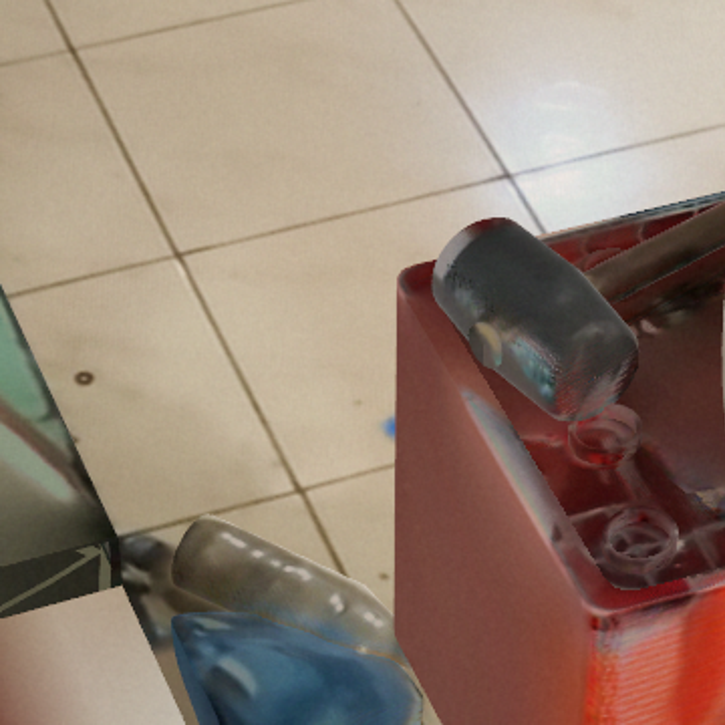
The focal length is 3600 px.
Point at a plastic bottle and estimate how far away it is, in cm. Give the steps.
Pixel: (256, 585)
Edges: (286, 626), (315, 562)
Apparent size = √((315 − 286)² + (626 − 562)²) = 70 px
Real size ≈ 5.5 cm
Depth = focal length × real size ÷ apparent size = 3600 × 5.5 ÷ 70 = 282.9 cm
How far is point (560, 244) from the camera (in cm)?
187.8
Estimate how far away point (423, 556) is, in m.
1.929
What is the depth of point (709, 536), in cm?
173.4
